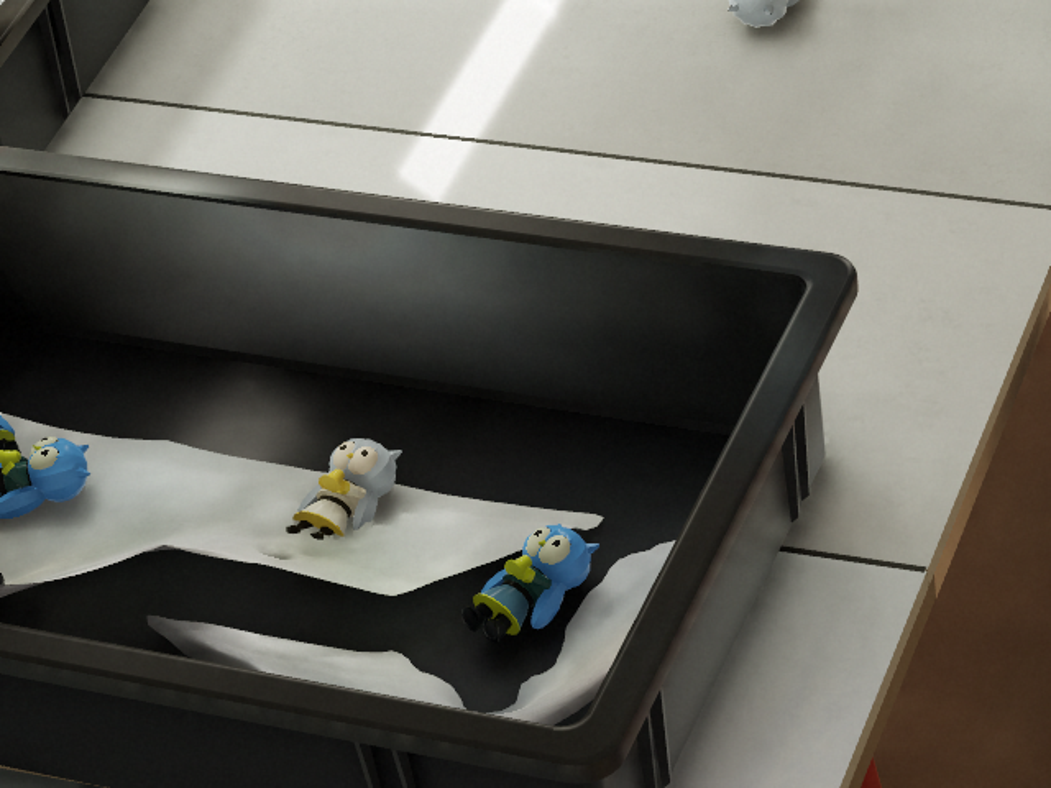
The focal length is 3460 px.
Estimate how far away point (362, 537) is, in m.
1.436
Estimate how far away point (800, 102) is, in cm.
166.6
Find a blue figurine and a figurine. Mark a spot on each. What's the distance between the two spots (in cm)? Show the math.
Blue figurine: at (27, 481), depth ~ 148.3 cm
Figurine: at (365, 480), depth ~ 145.3 cm
Difference in the image plane ~ 14.6 cm
Depth difference = 148.3 - 145.3 = 3.0 cm
Straight-line distance = sqrt(difference in the image plane**2 + depth difference**2) = sqrt(14.6**2 + 3.0**2) = 14.9 cm
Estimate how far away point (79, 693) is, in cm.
132.1
